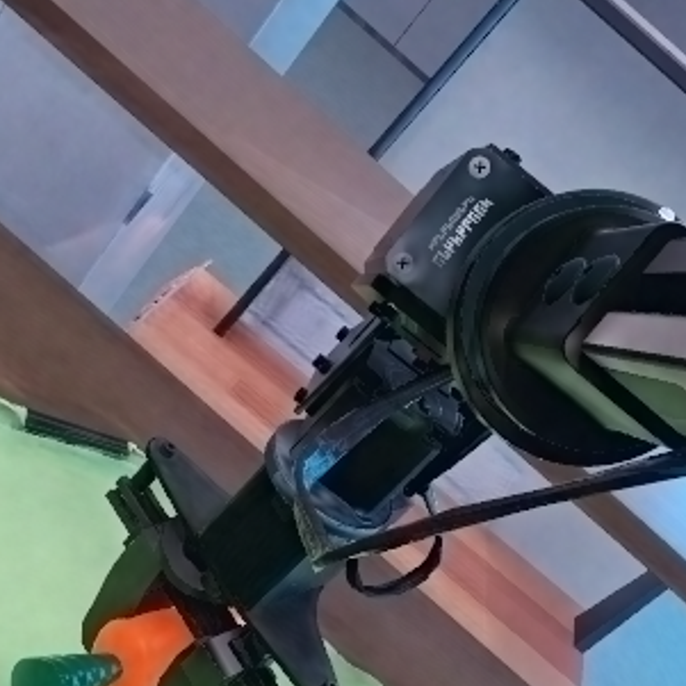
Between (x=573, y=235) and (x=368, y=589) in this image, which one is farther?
(x=368, y=589)

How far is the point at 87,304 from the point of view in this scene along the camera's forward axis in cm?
51.6

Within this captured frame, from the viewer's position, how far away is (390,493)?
0.28 m

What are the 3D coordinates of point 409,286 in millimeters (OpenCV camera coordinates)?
(12, -10, 190)

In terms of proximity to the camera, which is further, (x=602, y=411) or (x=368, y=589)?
(x=368, y=589)

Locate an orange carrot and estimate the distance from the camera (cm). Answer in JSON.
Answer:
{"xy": [119, 657], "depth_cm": 31.0}

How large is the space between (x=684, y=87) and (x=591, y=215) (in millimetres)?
547

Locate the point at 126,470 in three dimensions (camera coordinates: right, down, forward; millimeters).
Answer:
(-93, 55, 437)

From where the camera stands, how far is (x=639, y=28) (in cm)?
67.6

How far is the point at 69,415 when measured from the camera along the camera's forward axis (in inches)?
17.59

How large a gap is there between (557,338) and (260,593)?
167 millimetres

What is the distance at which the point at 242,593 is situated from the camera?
0.970ft

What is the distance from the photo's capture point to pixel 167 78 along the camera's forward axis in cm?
43.7

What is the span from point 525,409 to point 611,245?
3.3cm

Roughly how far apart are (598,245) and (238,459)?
35.8cm

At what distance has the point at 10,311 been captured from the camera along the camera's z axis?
47.1cm

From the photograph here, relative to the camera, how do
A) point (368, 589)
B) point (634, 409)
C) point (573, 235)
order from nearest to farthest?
point (634, 409) → point (573, 235) → point (368, 589)

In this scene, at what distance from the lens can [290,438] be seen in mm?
291
